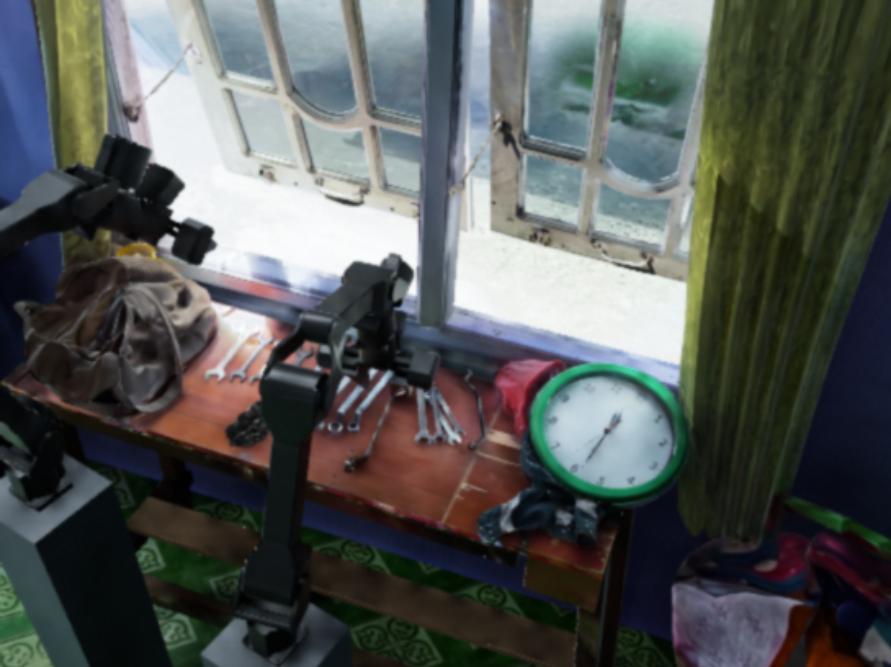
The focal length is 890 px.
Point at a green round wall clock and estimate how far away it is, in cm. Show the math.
Pixel: (623, 448)
Endpoints: (528, 412), (688, 454)
Apparent span = √((688 - 528)² + (454 - 412)²) = 165 px
Real span ≈ 27.4 cm
Distance = focal length × real span / apparent span = 890 × 27.4 / 165 = 147.8 cm
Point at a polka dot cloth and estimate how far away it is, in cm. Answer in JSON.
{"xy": [532, 512], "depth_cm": 138.8}
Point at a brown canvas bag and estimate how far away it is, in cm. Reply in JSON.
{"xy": [97, 335], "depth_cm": 153.2}
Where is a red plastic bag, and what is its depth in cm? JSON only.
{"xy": [515, 380], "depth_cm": 153.3}
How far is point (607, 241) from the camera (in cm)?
171.5
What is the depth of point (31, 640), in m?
1.932
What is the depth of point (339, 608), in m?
2.061
